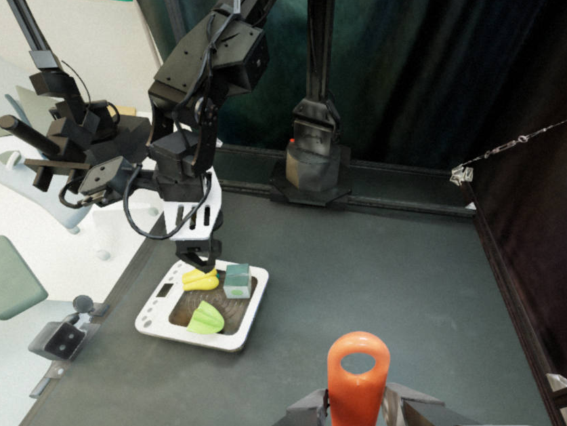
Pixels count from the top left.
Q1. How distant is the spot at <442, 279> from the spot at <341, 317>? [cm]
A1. 23.3 centimeters.

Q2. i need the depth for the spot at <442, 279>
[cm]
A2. 50.2 centimeters.

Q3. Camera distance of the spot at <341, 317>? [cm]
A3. 45.7 centimeters.

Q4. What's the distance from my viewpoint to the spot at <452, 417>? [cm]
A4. 6.8 centimeters.

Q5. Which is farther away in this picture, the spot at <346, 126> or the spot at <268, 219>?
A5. The spot at <346, 126>.

